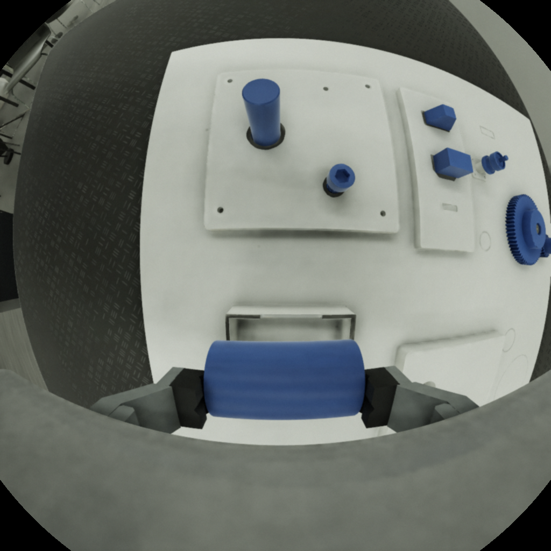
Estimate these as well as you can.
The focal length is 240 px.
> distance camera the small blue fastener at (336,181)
10.1cm
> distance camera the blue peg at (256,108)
8.1cm
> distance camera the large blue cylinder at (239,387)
7.4cm
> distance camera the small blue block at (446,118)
10.0cm
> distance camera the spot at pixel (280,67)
12.0cm
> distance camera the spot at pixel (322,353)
8.2cm
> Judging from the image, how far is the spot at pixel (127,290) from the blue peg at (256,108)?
13.9cm
